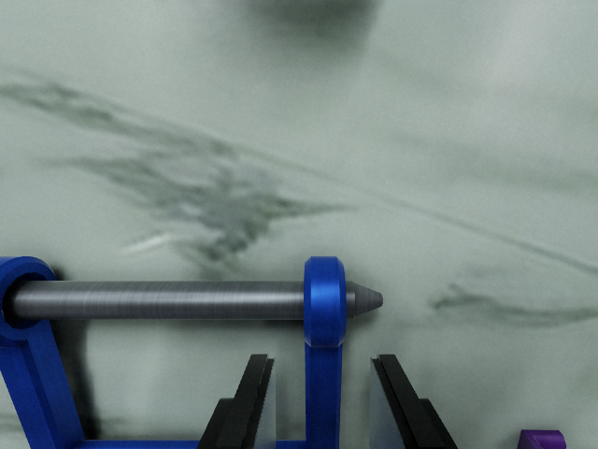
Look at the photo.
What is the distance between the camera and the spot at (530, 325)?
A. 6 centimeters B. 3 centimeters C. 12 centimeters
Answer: C
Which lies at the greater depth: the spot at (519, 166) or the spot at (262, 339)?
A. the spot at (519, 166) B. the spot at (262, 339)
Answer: B
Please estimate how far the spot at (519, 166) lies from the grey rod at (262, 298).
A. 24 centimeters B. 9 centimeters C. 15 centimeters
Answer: B
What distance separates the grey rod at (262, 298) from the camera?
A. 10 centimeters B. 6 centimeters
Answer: A
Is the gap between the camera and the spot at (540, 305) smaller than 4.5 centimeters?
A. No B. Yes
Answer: A
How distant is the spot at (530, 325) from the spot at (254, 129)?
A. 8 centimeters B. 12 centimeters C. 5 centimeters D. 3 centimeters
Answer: B
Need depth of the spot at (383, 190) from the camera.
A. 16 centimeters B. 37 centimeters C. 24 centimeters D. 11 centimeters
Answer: D
